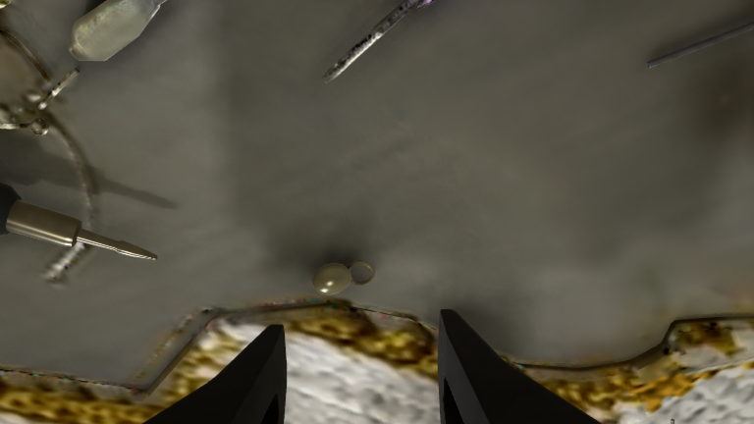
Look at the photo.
1. Is the thin rod left or right of the gripper, and by how much?
6.9 centimeters to the right, approximately.
2. Is the surface at (703, 376) left or right of the gripper, and by how much?
8.4 centimeters to the right, approximately.
3. Is the small oval charm left or right of the gripper, and by how much?
0.7 centimeters to the left, approximately.
4. Is the surface at (642, 416) left or right of the gripper, and by how much?
7.1 centimeters to the right, approximately.
5. Is the surface at (613, 372) left or right of the gripper, and by how much?
6.2 centimeters to the right, approximately.
